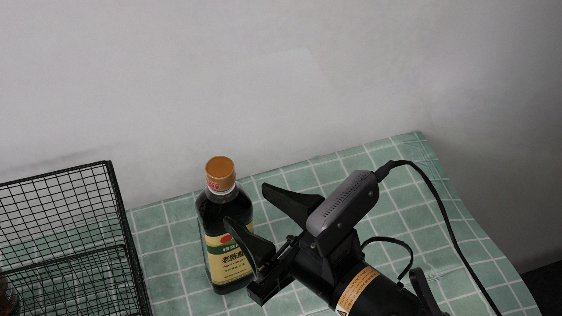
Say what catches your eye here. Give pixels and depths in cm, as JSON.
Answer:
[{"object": "black wire rack", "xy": [129, 250], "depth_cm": 70.8}]

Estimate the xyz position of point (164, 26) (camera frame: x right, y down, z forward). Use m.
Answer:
(-0.133, -0.151, 0.748)

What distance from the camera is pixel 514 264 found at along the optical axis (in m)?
1.689

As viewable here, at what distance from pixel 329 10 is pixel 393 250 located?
0.351 meters

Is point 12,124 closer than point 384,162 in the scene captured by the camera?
Yes

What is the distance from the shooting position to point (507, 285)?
0.901m

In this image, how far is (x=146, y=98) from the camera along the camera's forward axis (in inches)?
32.31

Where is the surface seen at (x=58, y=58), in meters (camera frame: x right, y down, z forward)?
(-0.249, -0.112, 0.731)

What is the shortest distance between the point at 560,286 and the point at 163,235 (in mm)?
1228

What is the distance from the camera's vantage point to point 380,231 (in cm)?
95.2

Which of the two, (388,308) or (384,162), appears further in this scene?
(384,162)

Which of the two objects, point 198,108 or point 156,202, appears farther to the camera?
point 156,202

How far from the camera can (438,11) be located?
0.887 metres

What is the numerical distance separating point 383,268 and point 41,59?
0.522 m

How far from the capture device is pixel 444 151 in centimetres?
115.9

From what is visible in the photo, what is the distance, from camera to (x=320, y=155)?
40.94 inches

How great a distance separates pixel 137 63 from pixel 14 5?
0.155m

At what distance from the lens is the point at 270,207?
0.977m
